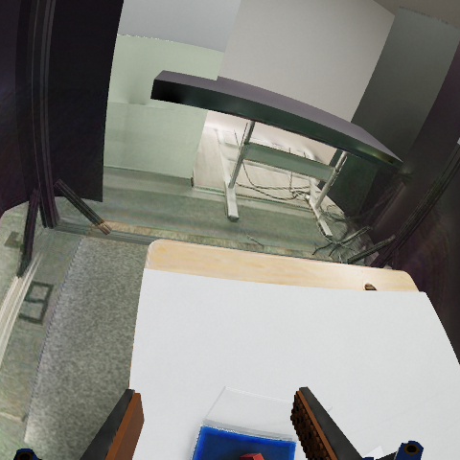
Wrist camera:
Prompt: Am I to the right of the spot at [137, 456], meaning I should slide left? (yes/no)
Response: Yes.

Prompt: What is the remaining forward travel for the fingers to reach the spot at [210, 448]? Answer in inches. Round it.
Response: I'd say 4 inches.

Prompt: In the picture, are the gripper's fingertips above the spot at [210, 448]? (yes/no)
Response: Yes.

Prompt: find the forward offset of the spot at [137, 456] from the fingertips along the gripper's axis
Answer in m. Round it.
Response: Around 0.09 meters to go.

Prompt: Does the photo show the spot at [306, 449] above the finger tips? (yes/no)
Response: No.

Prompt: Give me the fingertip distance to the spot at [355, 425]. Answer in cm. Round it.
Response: Looks like 36 centimeters.

